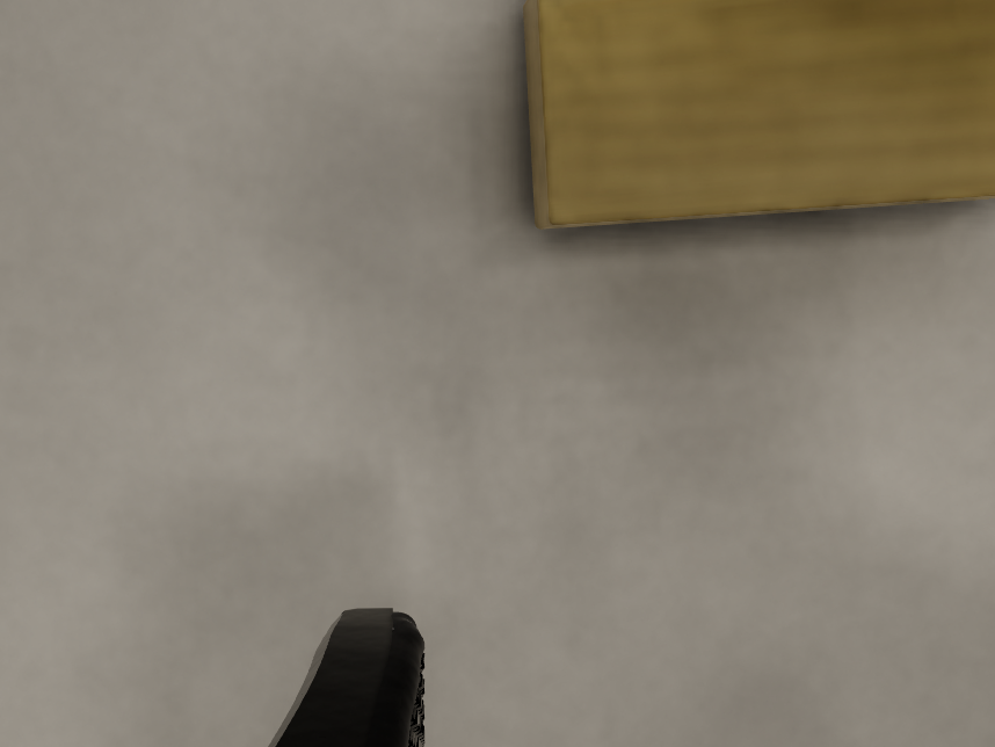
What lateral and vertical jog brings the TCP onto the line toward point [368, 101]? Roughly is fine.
5cm left; 3cm up
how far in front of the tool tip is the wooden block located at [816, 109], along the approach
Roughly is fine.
7cm
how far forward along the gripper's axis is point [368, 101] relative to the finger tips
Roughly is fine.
8cm
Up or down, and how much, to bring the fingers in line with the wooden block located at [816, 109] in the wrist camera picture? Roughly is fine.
3cm up
